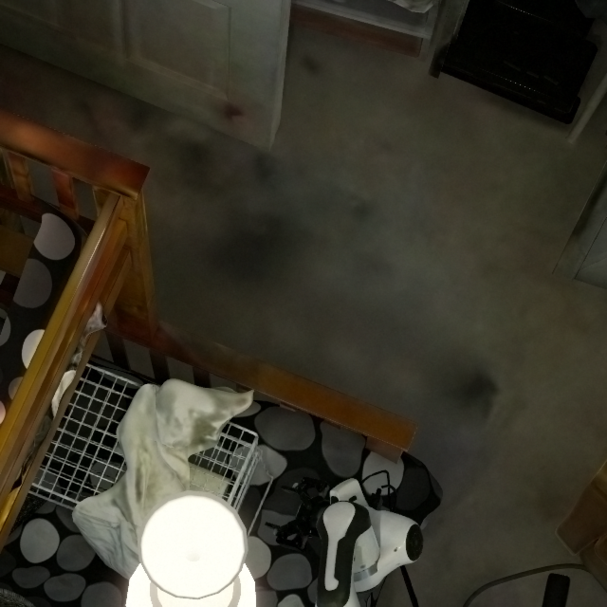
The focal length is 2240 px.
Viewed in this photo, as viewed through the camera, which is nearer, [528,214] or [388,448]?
[388,448]

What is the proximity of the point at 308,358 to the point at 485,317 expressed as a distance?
454mm

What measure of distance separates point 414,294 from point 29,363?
6.847 ft

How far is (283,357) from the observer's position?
5.545 m

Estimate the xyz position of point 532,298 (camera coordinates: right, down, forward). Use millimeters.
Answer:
(574, -13, 5613)

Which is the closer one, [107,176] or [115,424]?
[107,176]

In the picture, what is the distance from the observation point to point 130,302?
4.368 meters

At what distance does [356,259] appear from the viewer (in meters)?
5.626

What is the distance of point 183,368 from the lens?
5527 mm

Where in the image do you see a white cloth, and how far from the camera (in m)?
[147,424], 4.259 m

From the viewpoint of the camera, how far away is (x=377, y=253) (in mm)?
5633

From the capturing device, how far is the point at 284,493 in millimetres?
4649

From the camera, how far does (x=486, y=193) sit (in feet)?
18.670

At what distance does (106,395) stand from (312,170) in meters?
1.202

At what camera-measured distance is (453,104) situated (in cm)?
575.8

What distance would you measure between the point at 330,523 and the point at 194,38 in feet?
5.080

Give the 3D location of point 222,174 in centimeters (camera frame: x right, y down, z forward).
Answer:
(-20.6, -32.6, 567.9)

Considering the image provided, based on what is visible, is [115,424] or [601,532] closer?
[115,424]
